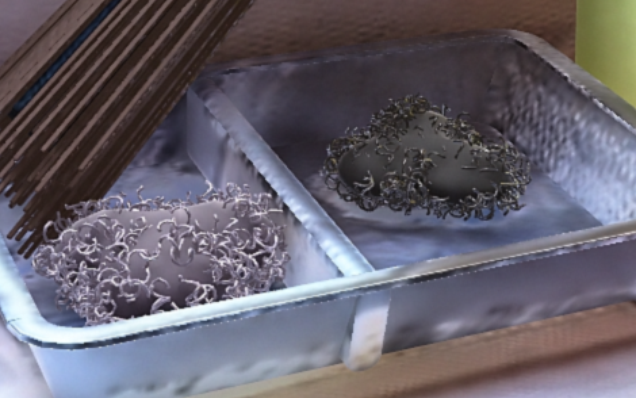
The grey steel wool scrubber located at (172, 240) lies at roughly 43.9 centimetres from the camera.
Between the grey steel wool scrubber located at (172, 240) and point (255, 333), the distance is 3.4 centimetres.
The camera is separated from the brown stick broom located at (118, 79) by 48.1 centimetres.
